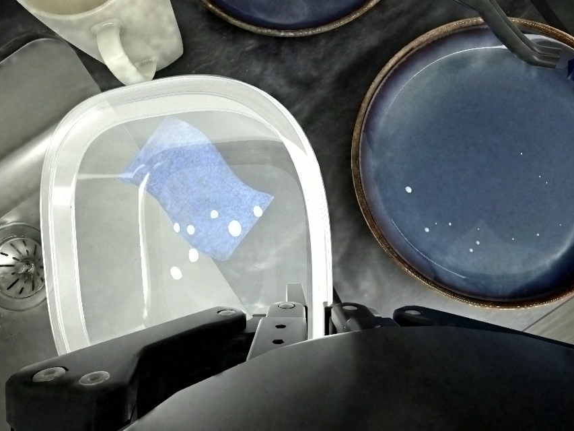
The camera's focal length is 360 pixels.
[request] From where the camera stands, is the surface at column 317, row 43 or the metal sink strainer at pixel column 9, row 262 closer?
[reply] The surface at column 317, row 43
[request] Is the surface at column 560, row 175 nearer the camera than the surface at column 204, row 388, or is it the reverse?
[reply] The surface at column 204, row 388
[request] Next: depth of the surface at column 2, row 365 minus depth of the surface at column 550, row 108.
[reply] 18.9 cm
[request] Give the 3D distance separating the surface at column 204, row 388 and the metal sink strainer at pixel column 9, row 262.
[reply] 61.0 cm
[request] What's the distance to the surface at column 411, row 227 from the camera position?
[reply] 27.9 cm
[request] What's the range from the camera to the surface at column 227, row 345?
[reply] 10.2 cm
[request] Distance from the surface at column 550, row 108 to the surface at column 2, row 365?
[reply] 68.0 cm
